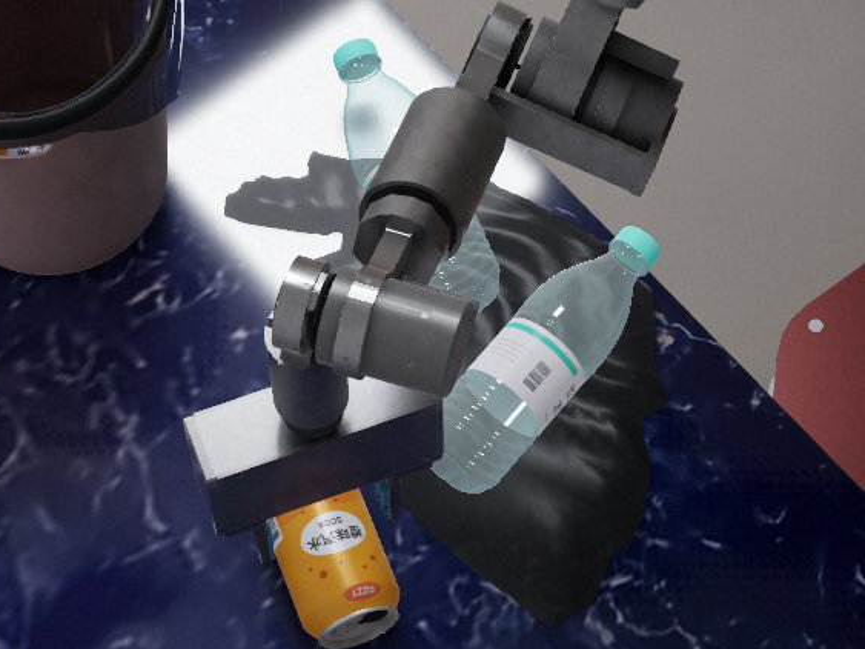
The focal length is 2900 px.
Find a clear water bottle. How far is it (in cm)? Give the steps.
Location: (515, 380)
Opposite edges: (439, 476), (634, 250)
Size in pixels = √((634 - 439)² + (476 - 250)²) = 298 px
Physical size ≈ 19.9 cm
Distance from the camera = focal length · physical size / size in pixels = 2900 · 19.9 / 298 = 193.7 cm
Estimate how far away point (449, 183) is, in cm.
158.7
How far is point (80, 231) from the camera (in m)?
1.934
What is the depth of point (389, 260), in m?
1.549
